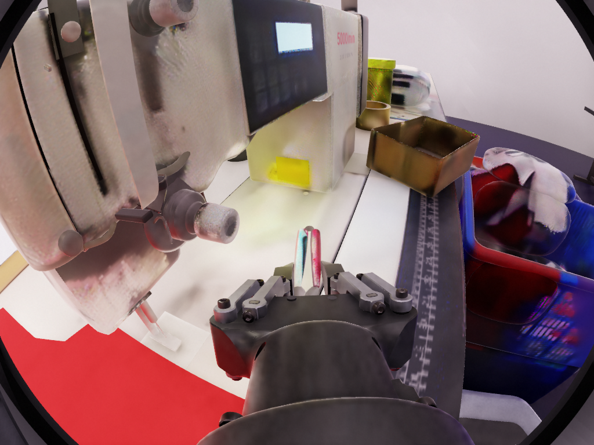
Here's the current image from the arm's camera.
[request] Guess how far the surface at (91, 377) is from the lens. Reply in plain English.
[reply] Around 16.7cm.
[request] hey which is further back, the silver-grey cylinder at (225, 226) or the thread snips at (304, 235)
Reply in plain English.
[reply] Looks like the thread snips.
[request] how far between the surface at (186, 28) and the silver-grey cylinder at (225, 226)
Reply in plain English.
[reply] Around 9.1cm.
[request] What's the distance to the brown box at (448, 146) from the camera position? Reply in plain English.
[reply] Roughly 42.7cm.
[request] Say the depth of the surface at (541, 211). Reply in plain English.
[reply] About 56.2cm.
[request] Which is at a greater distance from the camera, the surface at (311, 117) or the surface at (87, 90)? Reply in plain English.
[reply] The surface at (311, 117) is more distant.
